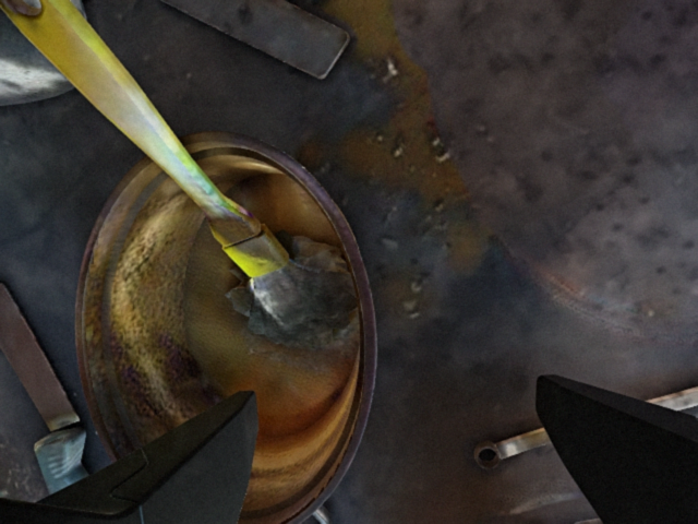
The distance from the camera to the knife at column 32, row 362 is 254 mm.
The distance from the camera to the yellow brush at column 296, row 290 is 200 mm.
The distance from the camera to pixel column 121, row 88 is 122 mm.
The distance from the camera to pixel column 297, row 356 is 223 mm.
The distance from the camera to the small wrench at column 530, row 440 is 214 mm.
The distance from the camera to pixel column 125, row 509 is 53 mm.
